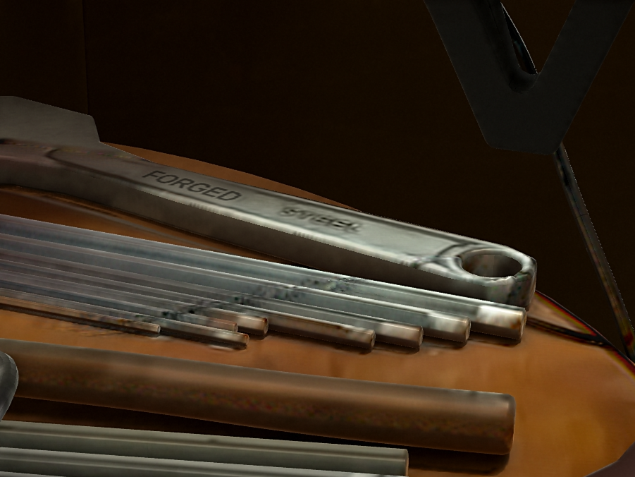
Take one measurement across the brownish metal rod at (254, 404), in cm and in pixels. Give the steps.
Real size ≈ 1.4 cm
Edge pixels: (252, 426), (259, 368)
Size in the image = √((259 − 252)² + (426 − 368)²) = 58 px
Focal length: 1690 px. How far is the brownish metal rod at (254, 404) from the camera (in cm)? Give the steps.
Depth = focal length × real size / size in the image = 1690 × 1.4 / 58 = 40.8 cm
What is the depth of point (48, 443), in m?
0.39
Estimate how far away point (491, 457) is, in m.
0.40
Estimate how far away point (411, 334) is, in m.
0.45
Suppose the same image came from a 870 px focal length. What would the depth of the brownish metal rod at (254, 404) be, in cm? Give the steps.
Depth = focal length × real size / size in the image = 870 × 1.4 / 58 = 21.0 cm
